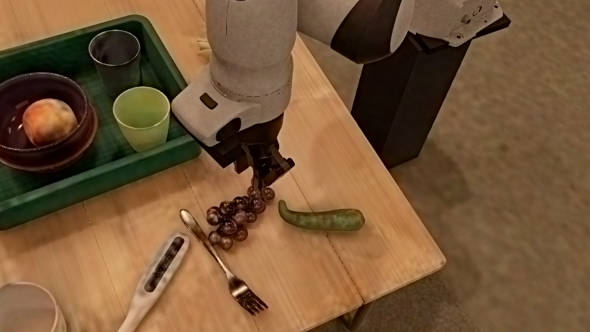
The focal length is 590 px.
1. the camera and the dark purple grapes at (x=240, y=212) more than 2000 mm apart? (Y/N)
N
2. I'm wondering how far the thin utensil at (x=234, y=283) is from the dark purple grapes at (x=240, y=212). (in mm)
102
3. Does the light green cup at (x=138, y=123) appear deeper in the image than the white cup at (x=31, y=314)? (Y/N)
Y
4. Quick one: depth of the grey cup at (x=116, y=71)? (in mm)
907
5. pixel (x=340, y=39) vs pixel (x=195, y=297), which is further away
pixel (x=195, y=297)
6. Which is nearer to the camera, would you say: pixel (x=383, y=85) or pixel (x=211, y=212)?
pixel (x=211, y=212)
